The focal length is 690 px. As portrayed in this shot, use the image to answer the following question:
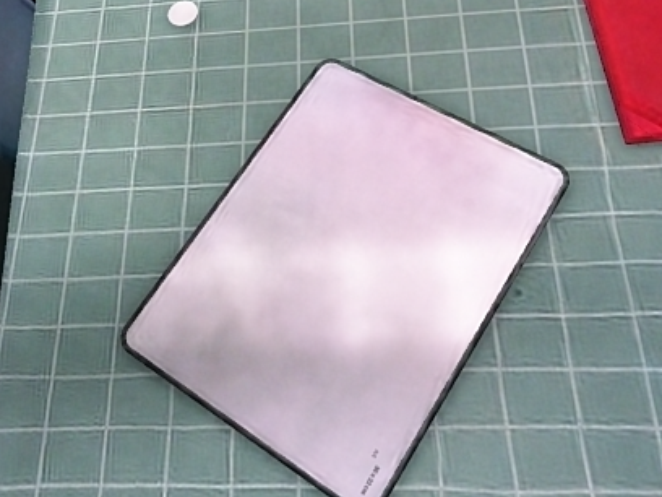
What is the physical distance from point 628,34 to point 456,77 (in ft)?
0.47

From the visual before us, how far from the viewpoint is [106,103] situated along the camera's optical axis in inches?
23.54

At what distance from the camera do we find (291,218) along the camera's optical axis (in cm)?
54.5

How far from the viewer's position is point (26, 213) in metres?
0.56

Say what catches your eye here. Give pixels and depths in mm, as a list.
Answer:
- silver-grey rounded rectangle (362,223): 541 mm

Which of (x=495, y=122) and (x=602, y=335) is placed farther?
(x=495, y=122)

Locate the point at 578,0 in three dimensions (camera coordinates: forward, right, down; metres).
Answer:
(0.606, 0.211, -0.213)

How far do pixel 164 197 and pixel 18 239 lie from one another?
0.13 metres

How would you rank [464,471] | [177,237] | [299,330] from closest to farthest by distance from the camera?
[464,471] < [299,330] < [177,237]

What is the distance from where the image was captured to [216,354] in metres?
0.51

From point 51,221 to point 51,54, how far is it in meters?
0.17

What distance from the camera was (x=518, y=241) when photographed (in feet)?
1.74

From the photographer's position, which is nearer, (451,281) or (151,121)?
(451,281)

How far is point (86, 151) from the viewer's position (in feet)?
1.91

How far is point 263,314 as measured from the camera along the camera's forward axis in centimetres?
52.0

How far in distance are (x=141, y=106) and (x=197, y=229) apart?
0.14 m

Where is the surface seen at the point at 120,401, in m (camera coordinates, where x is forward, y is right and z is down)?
(0.507, -0.157, 0.114)

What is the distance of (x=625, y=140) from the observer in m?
0.56
